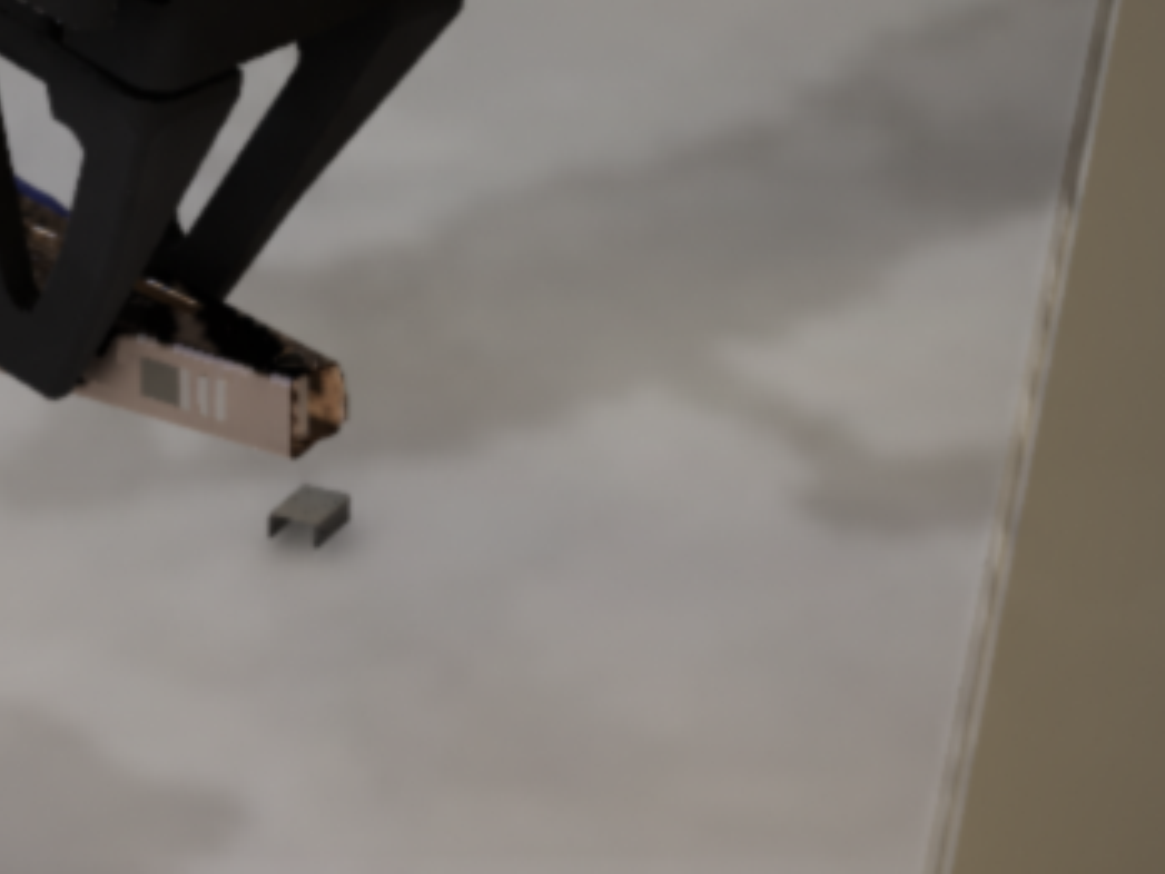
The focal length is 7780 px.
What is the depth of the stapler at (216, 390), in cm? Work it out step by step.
Real span: about 1.9 cm
Edge pixels: (196, 430), (254, 320)
Span in the image = sqrt((254 - 196)^2 + (430 - 320)^2) = 124 px
Distance from the camera = focal length * real span / span in the image = 7780 * 1.9 / 124 = 119.2 cm
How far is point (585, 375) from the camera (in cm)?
133.4
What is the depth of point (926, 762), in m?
1.20
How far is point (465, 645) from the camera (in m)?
1.24
